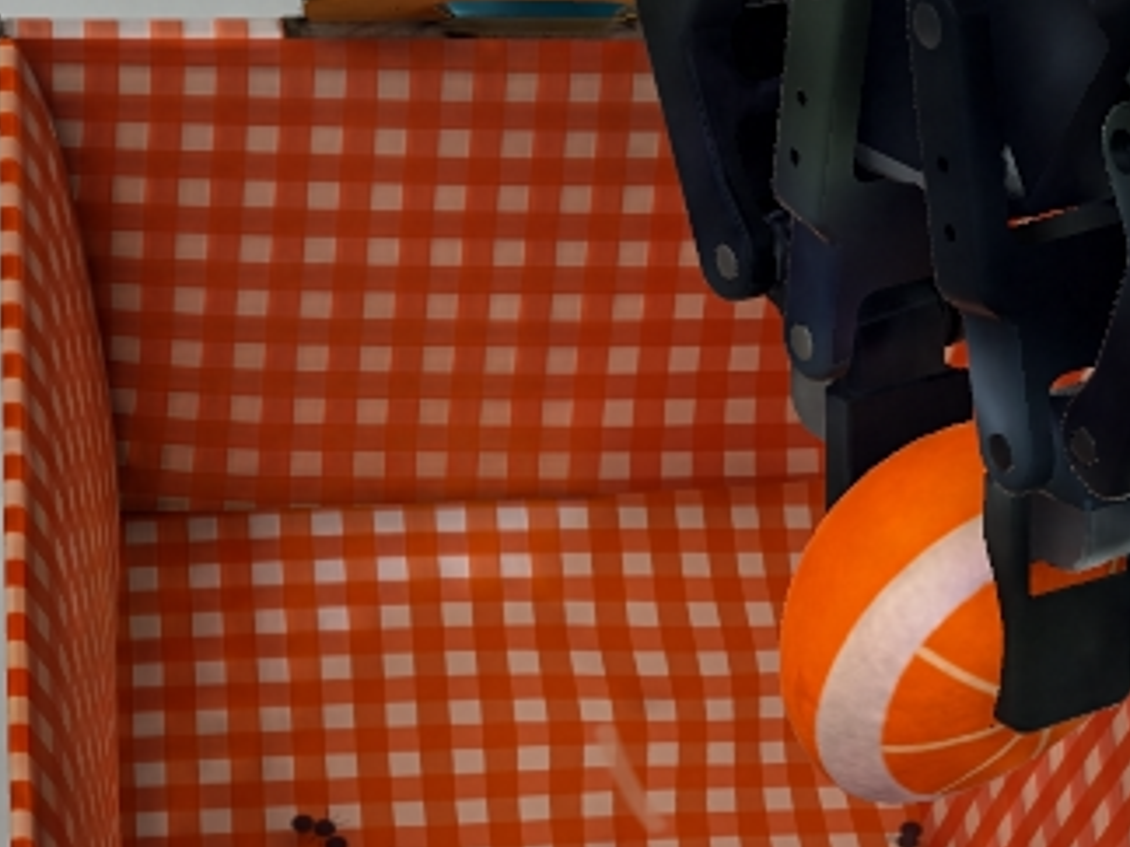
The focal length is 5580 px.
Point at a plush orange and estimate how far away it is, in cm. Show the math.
Position in the image: (858, 705)
Opposite edges: (850, 490), (968, 790)
Size in the image = √((968 − 850)² + (790 − 490)²) = 322 px
Real size ≈ 4.5 cm
Depth = focal length × real size ÷ size in the image = 5580 × 4.5 ÷ 322 = 78.0 cm
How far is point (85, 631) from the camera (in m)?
0.863
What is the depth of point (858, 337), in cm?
76.4
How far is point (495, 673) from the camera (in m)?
0.941
